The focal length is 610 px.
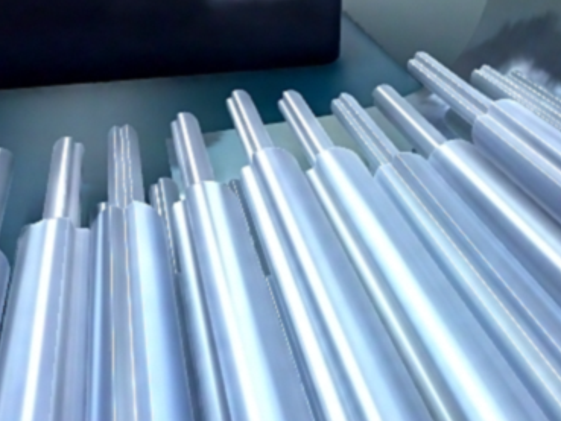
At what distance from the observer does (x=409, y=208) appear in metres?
0.10

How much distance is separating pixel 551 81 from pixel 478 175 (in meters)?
0.07

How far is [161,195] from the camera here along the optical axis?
134 millimetres

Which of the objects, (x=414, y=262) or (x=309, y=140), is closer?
(x=414, y=262)

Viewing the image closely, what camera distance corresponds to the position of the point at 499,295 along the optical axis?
8.3cm

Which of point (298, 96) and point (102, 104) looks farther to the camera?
point (102, 104)

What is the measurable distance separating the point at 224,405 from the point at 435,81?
91 mm

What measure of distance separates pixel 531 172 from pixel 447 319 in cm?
3.7

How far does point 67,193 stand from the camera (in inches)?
4.84

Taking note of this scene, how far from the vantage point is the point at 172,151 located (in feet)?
0.57

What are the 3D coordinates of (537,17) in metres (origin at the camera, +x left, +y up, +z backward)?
(-0.072, 0.054, -0.161)

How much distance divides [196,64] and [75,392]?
0.16 meters

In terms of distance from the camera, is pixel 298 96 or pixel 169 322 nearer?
pixel 169 322

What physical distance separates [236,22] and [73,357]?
0.519 ft

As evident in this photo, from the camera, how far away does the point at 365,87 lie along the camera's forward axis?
21.4 cm

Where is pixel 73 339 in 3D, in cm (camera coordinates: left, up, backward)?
(2.8, -1.7, -8.9)

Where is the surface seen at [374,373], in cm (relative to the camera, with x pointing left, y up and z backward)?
(-1.1, -1.9, -7.2)

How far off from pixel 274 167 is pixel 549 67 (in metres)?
0.09

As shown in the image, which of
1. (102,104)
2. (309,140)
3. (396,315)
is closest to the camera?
(396,315)

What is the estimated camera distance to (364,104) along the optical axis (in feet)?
0.66

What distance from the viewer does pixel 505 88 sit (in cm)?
13.6

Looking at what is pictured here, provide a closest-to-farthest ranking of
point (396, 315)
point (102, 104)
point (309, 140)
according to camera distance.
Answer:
1. point (396, 315)
2. point (309, 140)
3. point (102, 104)

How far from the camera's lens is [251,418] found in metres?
0.07
